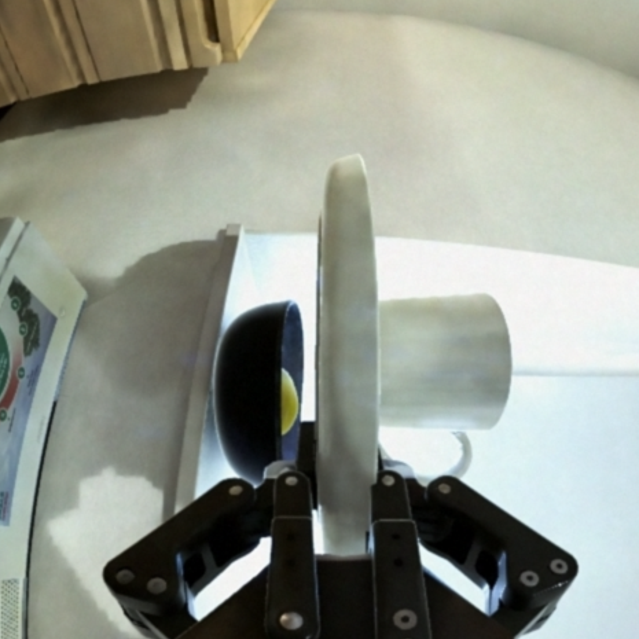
Does the spot at pixel <447, 418> appear deeper in the image than the white plate @ <351, 238>?
Yes

Which is nearer to the camera, would you say: the spot at pixel <24, 85> or the spot at pixel <253, 525>?
The spot at pixel <253, 525>

What's the camera depth reading for the spot at pixel <569, 559>?
7.9 cm

What's the distance to the spot at pixel <46, 136> from the camera position?
54.1 cm

Depth check: is the spot at pixel <228, 80> in front of the spot at pixel <366, 245> from the camera's point of view?
No

How long would a straight line from the white plate @ <351, 238> to the spot at pixel <46, 136> be?
71.5 cm

